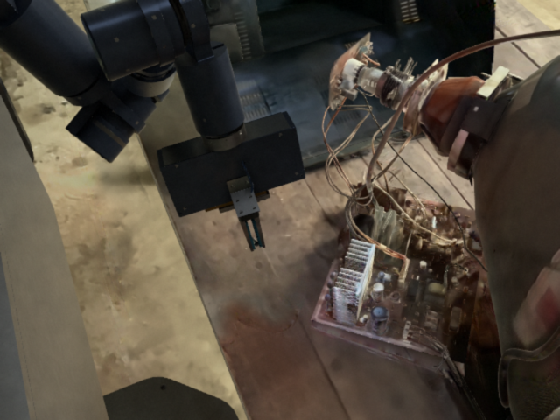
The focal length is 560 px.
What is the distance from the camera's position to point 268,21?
3.584 feet

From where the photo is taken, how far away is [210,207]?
669mm

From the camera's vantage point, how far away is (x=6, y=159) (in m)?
0.33

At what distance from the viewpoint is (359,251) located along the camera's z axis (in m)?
0.70

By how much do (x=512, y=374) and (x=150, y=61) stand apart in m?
0.45

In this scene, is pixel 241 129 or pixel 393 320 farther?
pixel 393 320

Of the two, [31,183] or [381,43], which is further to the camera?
[381,43]

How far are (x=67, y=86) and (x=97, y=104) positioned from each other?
0.264 feet

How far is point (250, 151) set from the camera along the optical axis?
638mm

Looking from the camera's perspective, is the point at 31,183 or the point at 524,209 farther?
the point at 524,209

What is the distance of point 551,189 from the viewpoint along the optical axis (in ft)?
1.40

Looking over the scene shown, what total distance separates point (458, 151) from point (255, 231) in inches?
10.98

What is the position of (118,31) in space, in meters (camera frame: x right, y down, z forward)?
(-0.146, -0.162, 0.506)

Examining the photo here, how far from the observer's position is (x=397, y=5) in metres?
1.02

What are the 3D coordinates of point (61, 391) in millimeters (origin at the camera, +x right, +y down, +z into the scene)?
(-101, 84, 259)

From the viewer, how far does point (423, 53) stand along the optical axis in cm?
100.4

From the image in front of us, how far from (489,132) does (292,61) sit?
502mm
